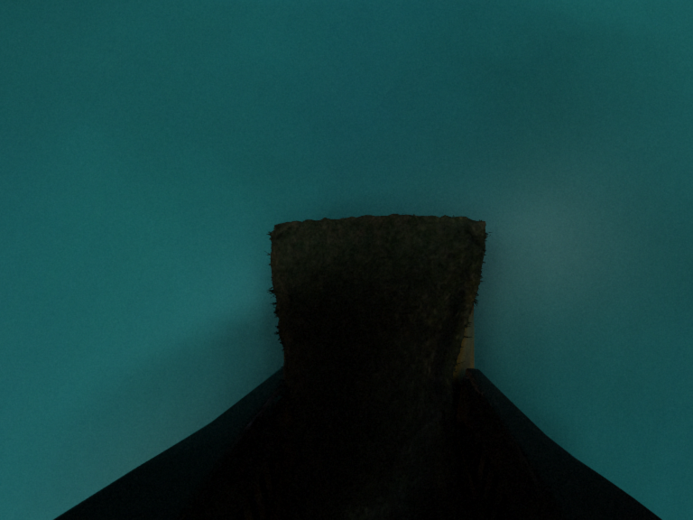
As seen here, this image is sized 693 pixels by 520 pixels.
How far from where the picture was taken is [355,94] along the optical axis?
129mm

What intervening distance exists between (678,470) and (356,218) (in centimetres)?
11.6

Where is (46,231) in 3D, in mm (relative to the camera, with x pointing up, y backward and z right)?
(9, -133, -93)

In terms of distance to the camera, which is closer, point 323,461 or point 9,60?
point 323,461

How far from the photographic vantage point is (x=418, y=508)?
80 mm

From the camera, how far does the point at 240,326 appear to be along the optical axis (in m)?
0.121

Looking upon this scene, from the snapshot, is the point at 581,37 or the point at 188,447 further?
the point at 581,37

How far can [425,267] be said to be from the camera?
0.284ft

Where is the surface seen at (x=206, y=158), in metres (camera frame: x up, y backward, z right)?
(0.033, -0.131, -0.044)

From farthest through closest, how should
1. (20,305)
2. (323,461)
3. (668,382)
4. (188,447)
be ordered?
(20,305) > (668,382) > (323,461) > (188,447)

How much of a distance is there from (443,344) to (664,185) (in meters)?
0.093

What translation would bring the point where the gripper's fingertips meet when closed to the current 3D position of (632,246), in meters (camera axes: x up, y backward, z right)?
(0.037, -0.012, 0.079)

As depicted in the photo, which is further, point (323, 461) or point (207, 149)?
point (207, 149)

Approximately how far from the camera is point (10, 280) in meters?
0.132

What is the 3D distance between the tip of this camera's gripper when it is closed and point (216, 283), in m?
0.060

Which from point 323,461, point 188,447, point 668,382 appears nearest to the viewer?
point 188,447

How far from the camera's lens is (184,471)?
0.181 feet

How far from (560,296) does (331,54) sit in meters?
0.108

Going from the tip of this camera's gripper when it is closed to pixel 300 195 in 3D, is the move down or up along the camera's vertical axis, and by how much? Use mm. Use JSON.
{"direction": "up", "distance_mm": 53}

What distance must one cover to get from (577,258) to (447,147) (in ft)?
0.176

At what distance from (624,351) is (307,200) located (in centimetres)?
10.7

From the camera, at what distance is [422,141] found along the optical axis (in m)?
0.124

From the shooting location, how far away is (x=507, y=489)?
61 millimetres

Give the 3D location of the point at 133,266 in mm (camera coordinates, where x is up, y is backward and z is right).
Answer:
(-2, -128, -65)

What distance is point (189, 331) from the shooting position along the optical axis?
0.403ft

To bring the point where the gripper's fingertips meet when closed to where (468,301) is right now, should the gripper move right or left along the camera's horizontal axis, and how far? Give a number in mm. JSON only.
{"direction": "right", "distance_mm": 19}

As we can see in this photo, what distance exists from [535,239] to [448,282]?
4.7 cm
